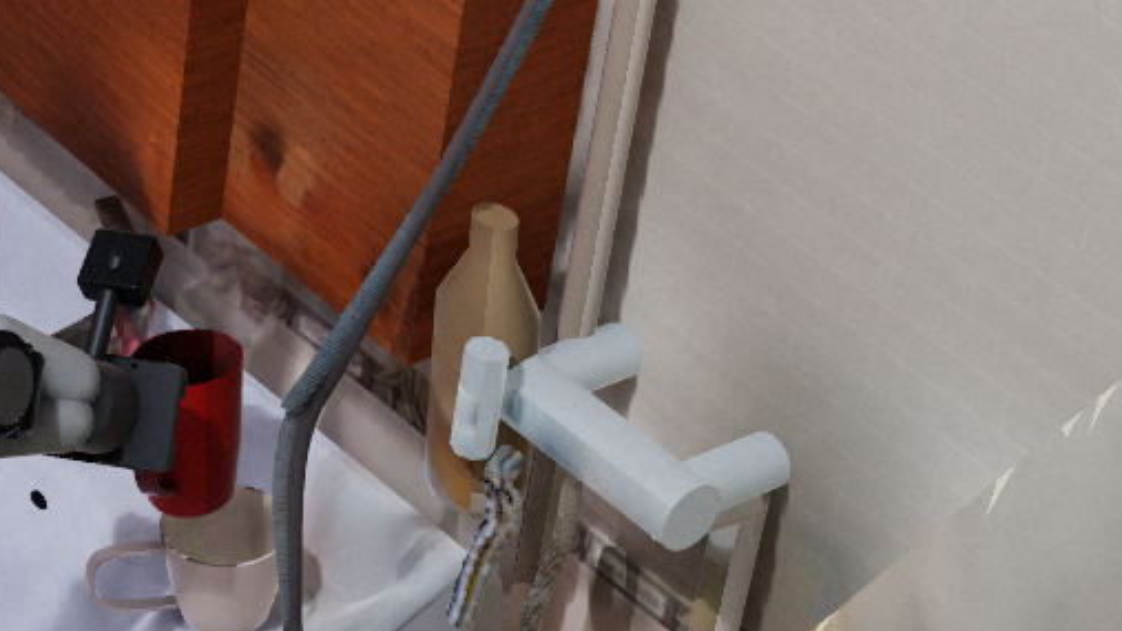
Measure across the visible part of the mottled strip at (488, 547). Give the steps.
Actual size ≈ 11.9 cm
Edges: (466, 630), (515, 447)
Size in the image = √((515 - 466)² + (630 - 447)²) = 189 px
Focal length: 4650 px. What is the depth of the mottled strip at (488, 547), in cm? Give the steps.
Distance from the camera = focal length · actual size / size in the image = 4650 · 11.9 / 189 = 292.8 cm
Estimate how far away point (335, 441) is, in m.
3.153
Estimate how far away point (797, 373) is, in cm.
276.3
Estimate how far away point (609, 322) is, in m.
2.885
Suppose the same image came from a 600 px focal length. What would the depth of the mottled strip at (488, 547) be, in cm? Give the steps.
Distance from the camera = focal length · actual size / size in the image = 600 · 11.9 / 189 = 37.8 cm
